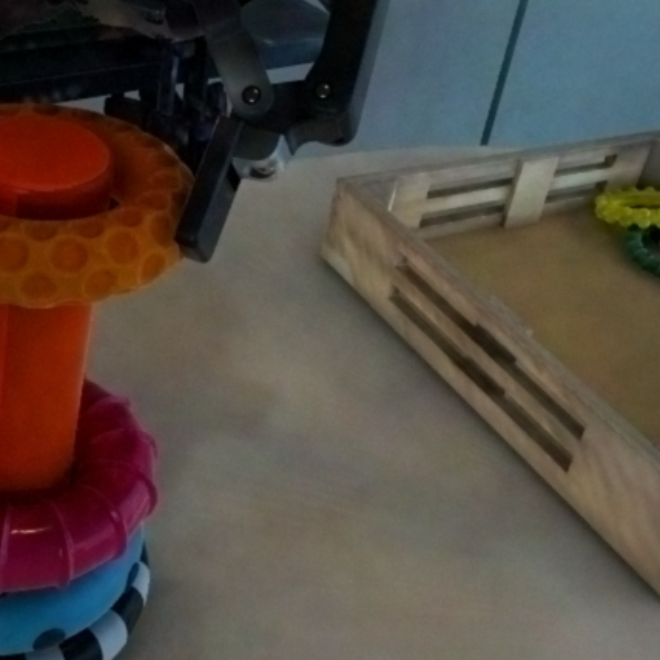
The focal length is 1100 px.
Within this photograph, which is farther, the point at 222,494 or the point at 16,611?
the point at 222,494

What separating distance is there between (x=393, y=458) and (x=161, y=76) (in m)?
0.398

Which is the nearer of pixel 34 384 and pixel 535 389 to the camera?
pixel 34 384

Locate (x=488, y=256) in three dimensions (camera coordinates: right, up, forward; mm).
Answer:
(98, 46, 680)

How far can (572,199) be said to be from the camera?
74.5 centimetres

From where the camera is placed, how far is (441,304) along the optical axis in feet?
1.871

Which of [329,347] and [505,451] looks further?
[329,347]

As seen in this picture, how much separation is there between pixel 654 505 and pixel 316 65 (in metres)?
0.269

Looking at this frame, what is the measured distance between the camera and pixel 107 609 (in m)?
0.378

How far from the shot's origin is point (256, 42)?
0.858 m

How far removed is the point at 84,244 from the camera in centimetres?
27.6

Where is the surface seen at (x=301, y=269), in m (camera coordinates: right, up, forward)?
(-0.017, 0.036, 0.638)

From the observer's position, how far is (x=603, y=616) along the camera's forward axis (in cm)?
46.5

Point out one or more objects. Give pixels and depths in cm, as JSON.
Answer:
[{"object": "pink ring", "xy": [56, 540], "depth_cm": 34.5}, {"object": "dark green ring", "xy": [631, 245], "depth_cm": 70.8}, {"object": "yellow toy ring", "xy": [619, 199], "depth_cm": 75.5}]

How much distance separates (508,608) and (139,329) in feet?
0.762

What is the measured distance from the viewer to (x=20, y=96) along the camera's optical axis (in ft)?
2.387

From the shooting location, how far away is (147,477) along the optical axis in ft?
1.223

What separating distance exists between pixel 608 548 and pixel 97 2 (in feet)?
1.080
